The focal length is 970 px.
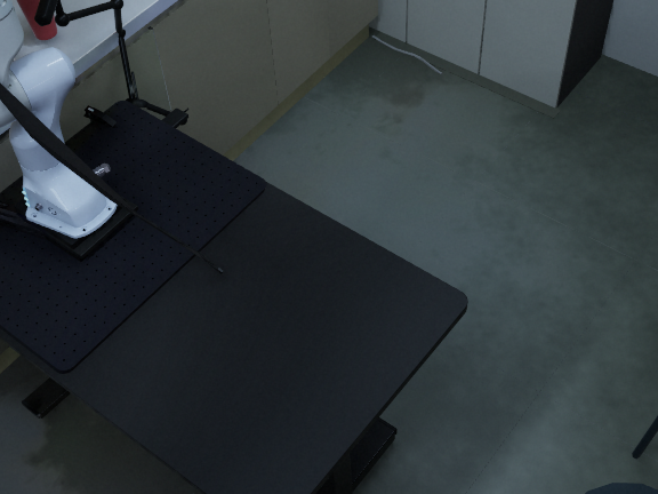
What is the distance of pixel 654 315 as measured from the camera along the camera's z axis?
296.9 centimetres

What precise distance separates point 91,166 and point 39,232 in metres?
0.245

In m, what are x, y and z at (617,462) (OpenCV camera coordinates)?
(0.791, 0.590, 2.670)

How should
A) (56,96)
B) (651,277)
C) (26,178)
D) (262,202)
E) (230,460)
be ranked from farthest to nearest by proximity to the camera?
(651,277), (262,202), (26,178), (56,96), (230,460)

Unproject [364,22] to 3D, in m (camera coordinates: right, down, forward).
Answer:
(0.136, -0.851, 3.690)

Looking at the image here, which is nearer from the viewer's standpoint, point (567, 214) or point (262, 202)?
point (262, 202)

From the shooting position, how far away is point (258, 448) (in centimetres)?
193.7

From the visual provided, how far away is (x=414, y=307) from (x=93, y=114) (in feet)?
3.295

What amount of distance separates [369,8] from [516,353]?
1.495 metres

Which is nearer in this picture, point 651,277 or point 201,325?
point 201,325

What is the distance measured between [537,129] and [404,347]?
1.658 meters

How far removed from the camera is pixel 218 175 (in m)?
2.392

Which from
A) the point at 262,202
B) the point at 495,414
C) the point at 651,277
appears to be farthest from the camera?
the point at 651,277

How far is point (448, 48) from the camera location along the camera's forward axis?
3689 mm

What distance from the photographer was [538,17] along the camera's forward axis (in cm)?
332.1

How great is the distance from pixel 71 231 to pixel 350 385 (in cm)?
74.1

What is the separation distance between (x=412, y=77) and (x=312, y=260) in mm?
1649

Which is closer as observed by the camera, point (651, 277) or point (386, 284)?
point (386, 284)

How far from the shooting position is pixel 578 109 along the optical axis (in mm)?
3547

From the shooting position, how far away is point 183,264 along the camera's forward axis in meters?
2.224

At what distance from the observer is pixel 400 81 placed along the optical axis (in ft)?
12.076

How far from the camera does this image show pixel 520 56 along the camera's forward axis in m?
3.489

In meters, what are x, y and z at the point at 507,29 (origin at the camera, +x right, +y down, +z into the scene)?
(0.632, -0.769, 3.441)
